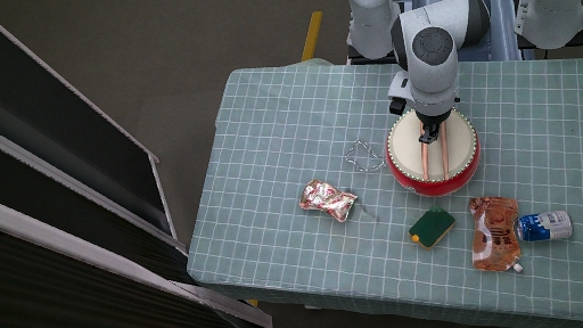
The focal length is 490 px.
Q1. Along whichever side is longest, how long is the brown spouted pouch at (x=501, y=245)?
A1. approximately 0.19 meters

